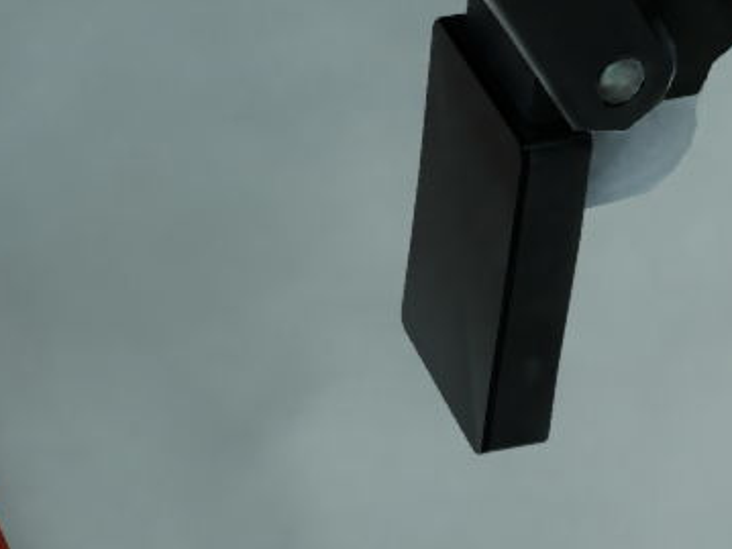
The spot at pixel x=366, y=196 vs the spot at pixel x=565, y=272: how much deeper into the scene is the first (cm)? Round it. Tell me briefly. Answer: Around 11 cm, I think.
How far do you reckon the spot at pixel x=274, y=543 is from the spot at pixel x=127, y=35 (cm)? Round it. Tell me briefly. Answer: 10 cm
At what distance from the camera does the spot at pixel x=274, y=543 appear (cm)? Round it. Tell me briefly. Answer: About 44 cm.
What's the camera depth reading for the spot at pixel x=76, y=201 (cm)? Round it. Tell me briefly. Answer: Roughly 48 cm from the viewpoint.
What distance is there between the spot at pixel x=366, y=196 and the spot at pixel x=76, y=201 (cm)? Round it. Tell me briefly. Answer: Estimated: 3 cm.
